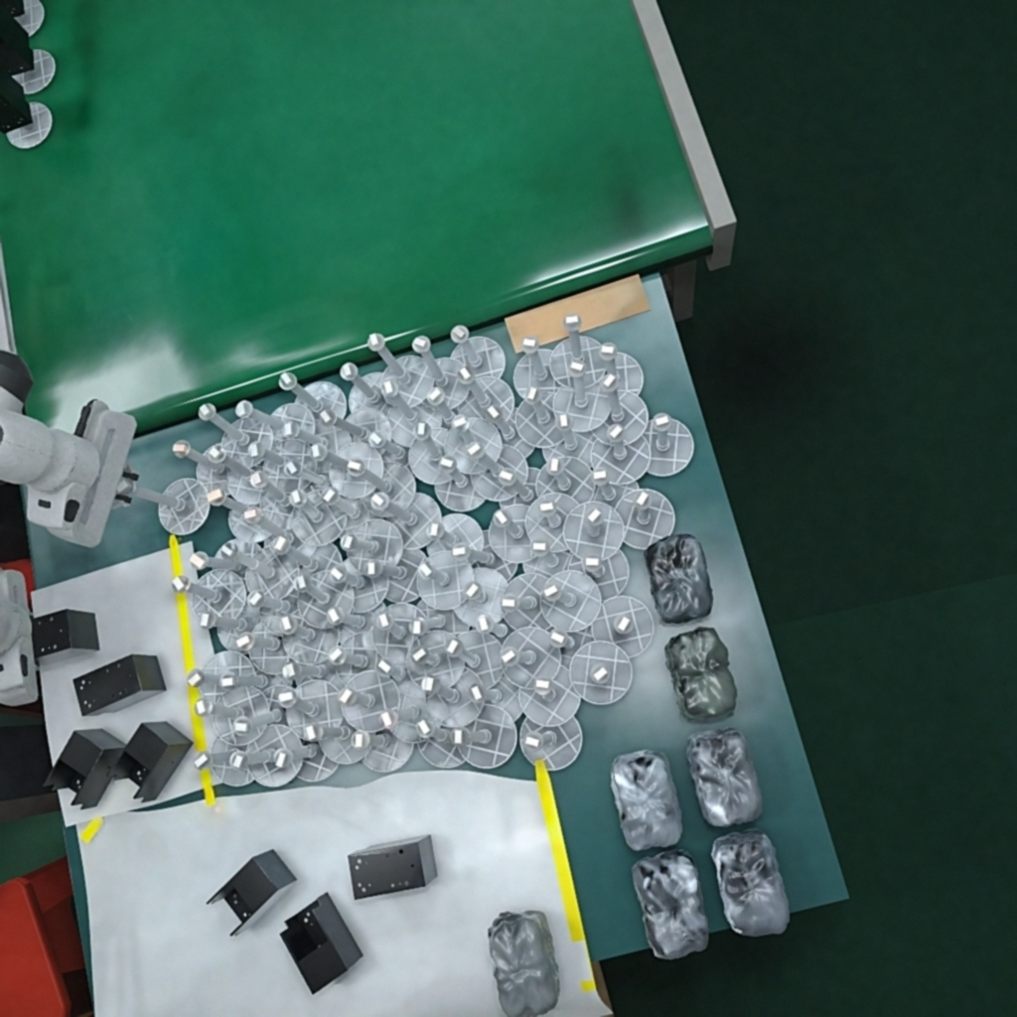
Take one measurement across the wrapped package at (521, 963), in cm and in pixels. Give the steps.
Actual size ~ 9.2 cm
Edge pixels: (492, 968), (554, 958)
Size in the image = sqrt((554 - 492)**2 + (968 - 958)**2) = 63 px
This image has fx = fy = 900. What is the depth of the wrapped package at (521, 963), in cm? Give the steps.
Distance = focal length * actual size / size in the image = 900 * 9.2 / 63 = 131.4 cm
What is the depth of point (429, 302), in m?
1.537
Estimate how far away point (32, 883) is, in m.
1.738
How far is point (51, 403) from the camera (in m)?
1.621
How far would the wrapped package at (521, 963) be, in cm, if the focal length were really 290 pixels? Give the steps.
Distance = focal length * actual size / size in the image = 290 * 9.2 / 63 = 42.3 cm
